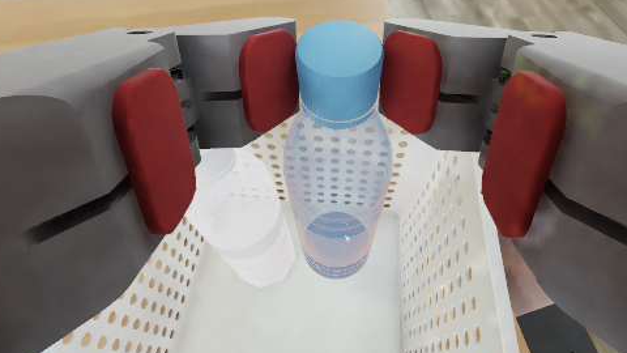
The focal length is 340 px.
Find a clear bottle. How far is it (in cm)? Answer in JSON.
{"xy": [324, 171], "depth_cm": 14.6}
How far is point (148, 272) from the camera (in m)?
0.279
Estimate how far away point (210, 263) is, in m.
0.373
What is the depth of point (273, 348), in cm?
32.7
